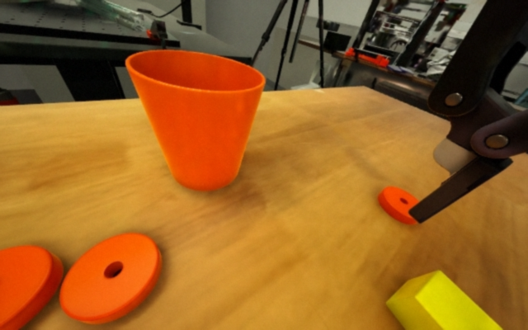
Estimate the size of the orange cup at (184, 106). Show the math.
True span ≈ 8.7 cm
Edge pixels: (167, 164), (201, 52)
Span in the image = sqrt((201 - 167)^2 + (164 - 52)^2) = 117 px
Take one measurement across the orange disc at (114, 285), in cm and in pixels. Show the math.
True span ≈ 3.7 cm
Edge pixels: (89, 249), (132, 309)
Span in the image = sqrt((132 - 89)^2 + (309 - 249)^2) = 74 px
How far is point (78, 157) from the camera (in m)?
0.141
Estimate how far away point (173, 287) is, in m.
0.091
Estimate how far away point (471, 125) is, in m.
0.065
